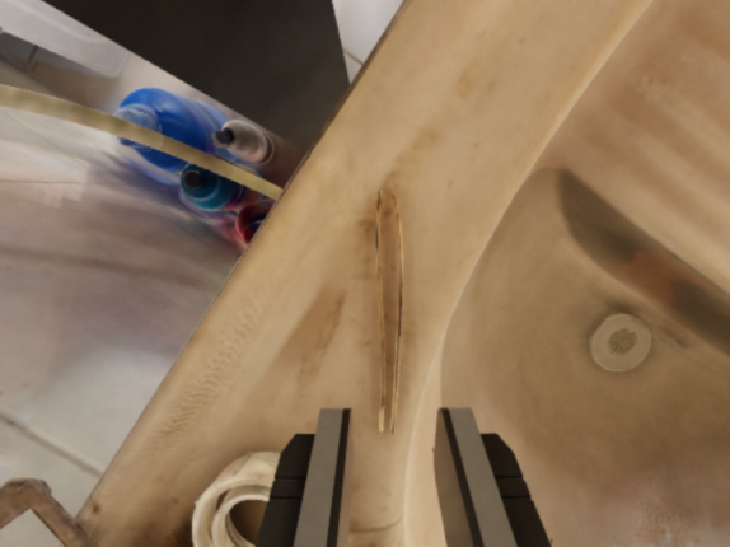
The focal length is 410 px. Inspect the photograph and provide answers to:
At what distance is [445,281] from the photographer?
139 millimetres

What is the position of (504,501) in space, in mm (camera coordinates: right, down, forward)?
(25, 41, 73)

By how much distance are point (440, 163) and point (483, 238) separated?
0.03m

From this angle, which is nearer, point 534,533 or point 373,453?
point 534,533

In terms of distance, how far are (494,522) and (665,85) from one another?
23.5 cm

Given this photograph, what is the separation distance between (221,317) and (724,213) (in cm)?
27.3

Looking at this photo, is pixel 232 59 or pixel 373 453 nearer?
pixel 373 453

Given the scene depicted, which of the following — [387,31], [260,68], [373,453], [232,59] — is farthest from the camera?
[260,68]

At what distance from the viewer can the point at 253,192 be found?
895mm

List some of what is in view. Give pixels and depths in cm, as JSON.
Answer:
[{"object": "bottle", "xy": [242, 132], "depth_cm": 80.9}, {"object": "rusty metal bracket", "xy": [1, 508], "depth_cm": 14.5}]

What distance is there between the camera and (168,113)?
0.75m

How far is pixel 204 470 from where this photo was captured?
0.16 metres

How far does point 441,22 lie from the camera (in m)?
0.12

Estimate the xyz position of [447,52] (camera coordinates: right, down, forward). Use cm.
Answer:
(2.5, -6.8, 12.4)

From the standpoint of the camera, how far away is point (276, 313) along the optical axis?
142 mm

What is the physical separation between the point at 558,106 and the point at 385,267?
77 millimetres

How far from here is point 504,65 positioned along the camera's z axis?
0.411ft

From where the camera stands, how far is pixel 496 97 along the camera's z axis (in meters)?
0.13
